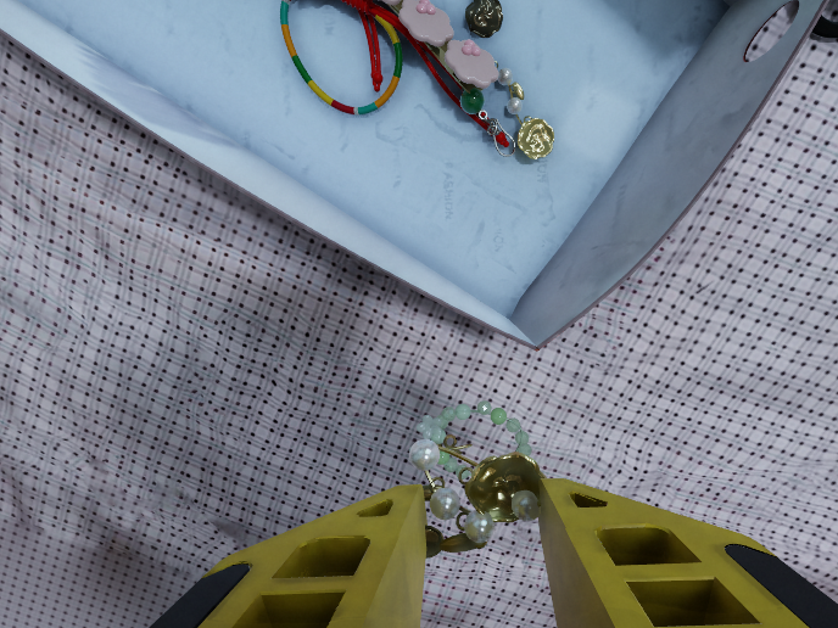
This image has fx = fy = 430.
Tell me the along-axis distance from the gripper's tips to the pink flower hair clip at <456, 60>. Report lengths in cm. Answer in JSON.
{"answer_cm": 11.8}
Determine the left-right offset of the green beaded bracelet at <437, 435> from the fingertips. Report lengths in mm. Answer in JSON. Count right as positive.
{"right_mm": -17}
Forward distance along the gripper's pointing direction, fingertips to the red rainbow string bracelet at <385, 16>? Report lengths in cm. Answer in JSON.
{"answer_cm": 13.3}
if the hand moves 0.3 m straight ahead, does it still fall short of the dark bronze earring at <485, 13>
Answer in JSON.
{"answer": false}
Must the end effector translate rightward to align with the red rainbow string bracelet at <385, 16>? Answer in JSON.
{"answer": false}
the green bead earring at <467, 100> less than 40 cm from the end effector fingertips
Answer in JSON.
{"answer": true}
